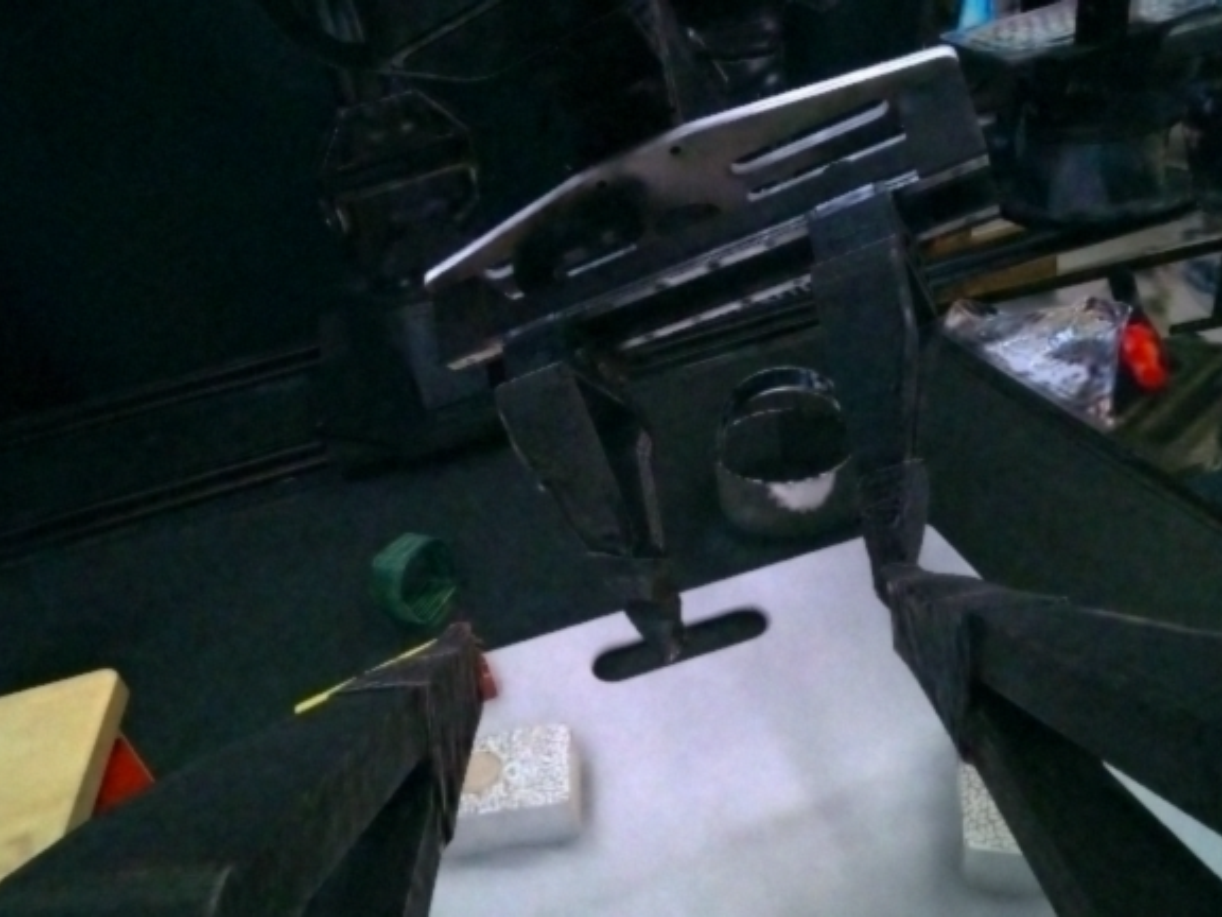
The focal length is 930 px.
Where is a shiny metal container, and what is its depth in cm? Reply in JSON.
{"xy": [786, 518], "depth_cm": 46.4}
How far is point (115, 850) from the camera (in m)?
0.08
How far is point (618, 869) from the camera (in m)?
0.32
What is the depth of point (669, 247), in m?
0.23
